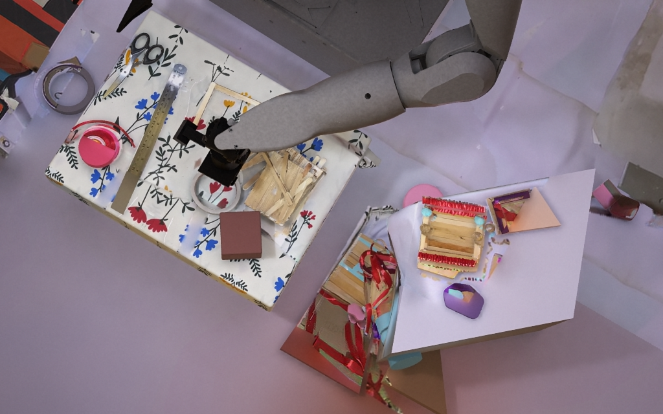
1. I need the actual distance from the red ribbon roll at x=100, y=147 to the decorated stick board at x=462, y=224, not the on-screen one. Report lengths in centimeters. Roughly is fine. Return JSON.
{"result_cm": 72}
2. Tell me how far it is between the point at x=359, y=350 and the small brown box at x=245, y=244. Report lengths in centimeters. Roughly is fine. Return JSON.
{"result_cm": 40}
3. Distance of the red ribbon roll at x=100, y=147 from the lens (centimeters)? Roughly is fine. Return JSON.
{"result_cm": 260}
